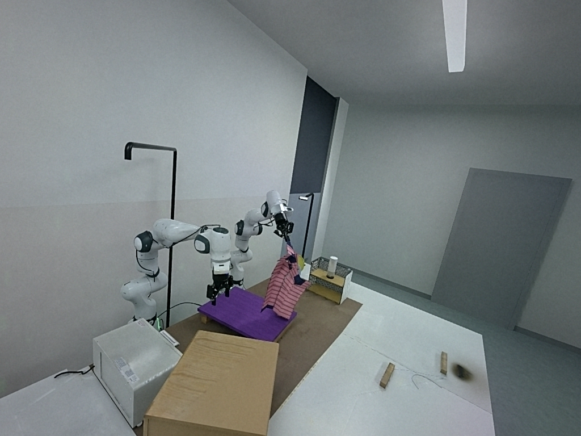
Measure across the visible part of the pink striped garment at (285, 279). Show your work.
Real size ≈ 21.6 cm
Edges: (271, 274), (306, 287)
Size in pixels = √((306 - 271)² + (287 - 274)²) = 37 px
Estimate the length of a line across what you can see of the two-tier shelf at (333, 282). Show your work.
Real size ≈ 34.6 cm
Edges: (309, 273), (348, 288)
Size in pixels = √((348 - 309)² + (288 - 273)²) = 42 px
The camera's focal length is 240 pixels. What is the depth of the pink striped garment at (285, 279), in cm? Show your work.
Depth = focal length × real size / size in pixels = 240 × 21.6 / 37 = 140.1 cm
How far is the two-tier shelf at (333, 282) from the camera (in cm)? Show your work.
Depth = focal length × real size / size in pixels = 240 × 34.6 / 42 = 197.7 cm
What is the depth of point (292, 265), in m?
1.386
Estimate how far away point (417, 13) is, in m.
1.734
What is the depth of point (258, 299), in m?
1.683
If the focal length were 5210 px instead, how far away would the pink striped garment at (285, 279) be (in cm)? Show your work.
Depth = focal length × real size / size in pixels = 5210 × 21.6 / 37 = 3041.5 cm
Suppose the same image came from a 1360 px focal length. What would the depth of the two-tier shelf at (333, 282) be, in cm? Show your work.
Depth = focal length × real size / size in pixels = 1360 × 34.6 / 42 = 1120.4 cm
